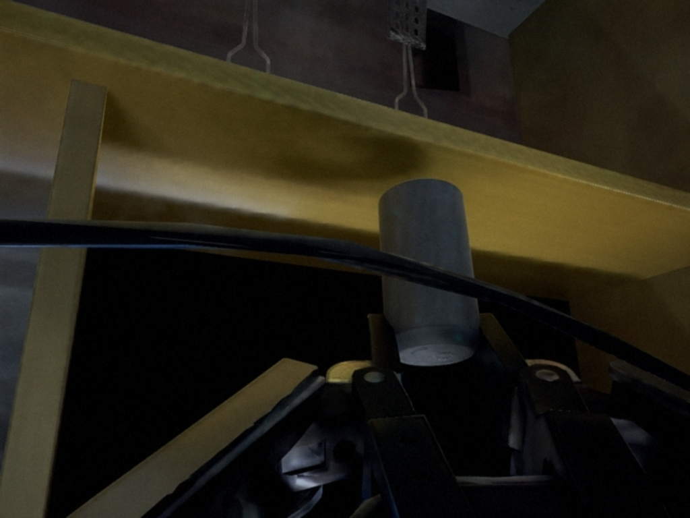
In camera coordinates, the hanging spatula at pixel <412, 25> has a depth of 35 cm.
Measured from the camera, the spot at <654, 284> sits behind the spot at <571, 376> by 19 cm.
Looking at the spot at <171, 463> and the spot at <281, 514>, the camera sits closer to the spot at <171, 463>.
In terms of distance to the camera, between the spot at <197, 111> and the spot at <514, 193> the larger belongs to the spot at <514, 193>.
